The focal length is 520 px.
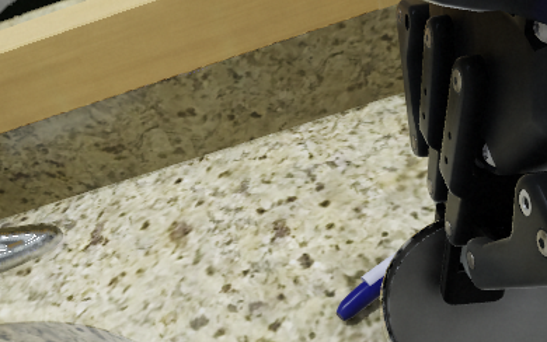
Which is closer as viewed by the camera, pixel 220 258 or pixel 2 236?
pixel 220 258

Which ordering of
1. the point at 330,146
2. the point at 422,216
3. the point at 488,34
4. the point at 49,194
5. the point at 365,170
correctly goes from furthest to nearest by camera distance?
the point at 49,194, the point at 330,146, the point at 365,170, the point at 422,216, the point at 488,34

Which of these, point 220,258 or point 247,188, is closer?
point 220,258

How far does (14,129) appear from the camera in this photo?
38.6cm

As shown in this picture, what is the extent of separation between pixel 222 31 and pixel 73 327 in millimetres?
222

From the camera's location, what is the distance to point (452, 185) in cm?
15.3

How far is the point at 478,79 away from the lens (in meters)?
0.129

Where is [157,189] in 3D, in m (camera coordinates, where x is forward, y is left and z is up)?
(0.414, 0.093, -0.015)

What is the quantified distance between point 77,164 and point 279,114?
0.169 metres

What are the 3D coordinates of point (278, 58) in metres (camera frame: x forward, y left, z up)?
(0.386, -0.003, 0.084)

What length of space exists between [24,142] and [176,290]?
0.573ft

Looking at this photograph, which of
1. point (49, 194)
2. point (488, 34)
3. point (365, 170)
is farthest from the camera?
point (49, 194)

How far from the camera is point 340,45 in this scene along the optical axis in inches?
15.30

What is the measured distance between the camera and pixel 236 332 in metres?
0.301

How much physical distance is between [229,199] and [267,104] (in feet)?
0.271

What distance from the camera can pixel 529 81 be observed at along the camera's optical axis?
112 mm

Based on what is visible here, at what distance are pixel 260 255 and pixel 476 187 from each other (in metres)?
0.203

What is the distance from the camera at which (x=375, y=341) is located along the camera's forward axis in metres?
0.277

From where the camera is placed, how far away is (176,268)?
0.348 metres

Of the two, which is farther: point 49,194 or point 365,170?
point 49,194

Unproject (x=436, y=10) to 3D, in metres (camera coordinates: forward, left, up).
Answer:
(0.164, -0.051, 0.050)

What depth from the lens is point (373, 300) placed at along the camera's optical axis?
289 mm

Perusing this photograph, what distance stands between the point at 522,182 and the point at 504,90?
2.3cm
